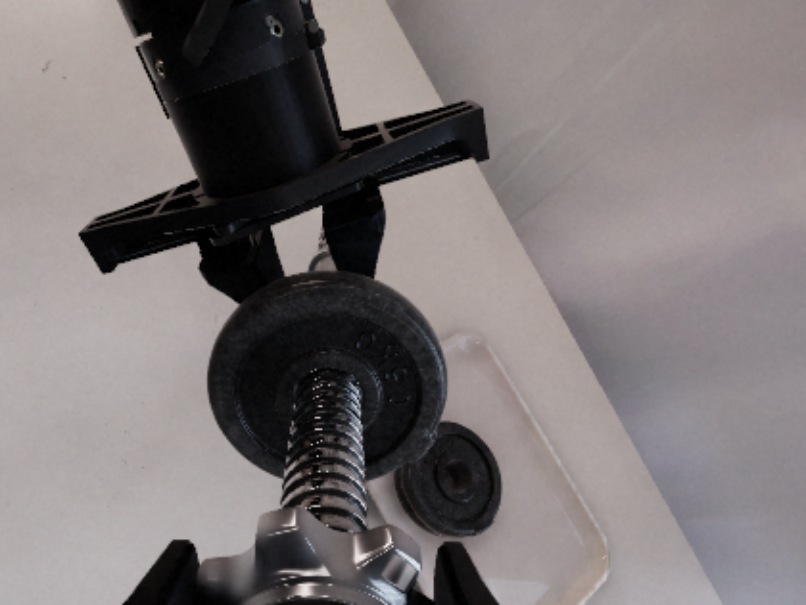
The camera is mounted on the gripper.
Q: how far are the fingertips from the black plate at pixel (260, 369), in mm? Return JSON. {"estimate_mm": 85}
